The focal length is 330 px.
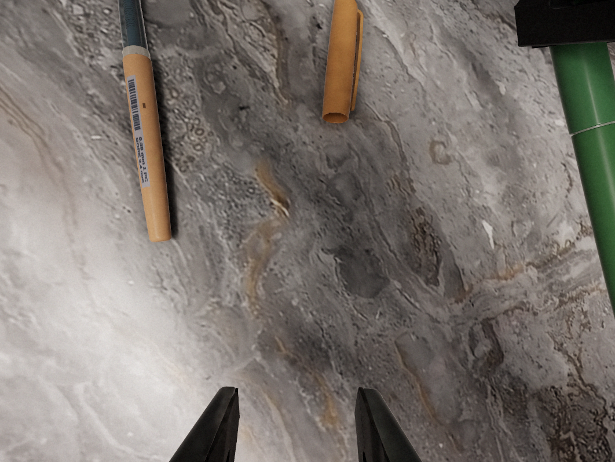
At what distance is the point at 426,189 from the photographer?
0.177 meters

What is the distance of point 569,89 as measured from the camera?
0.370ft

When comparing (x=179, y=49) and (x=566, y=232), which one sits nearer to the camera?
(x=179, y=49)

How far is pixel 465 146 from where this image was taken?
184 millimetres

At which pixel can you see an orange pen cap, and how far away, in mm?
(342, 32), 158 mm

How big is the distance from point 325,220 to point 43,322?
13.2 centimetres

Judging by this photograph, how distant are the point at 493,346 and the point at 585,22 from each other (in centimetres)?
14.6

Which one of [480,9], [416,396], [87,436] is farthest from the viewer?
[480,9]

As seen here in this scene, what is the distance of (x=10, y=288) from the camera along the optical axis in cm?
13.0

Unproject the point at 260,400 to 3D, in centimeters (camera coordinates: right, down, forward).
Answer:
(-2.2, 7.9, 15.1)

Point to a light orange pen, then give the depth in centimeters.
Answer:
[146,164], 13.5 centimeters

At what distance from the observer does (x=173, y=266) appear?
0.146 m

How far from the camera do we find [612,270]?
0.113 m

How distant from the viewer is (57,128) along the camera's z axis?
0.138 meters

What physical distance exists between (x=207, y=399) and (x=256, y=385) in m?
0.023

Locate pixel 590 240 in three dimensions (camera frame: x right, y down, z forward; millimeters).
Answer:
(160, 6, 199)

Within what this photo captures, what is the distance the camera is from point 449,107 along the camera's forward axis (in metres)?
0.183

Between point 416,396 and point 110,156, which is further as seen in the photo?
point 416,396

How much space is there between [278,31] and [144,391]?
18.0 cm
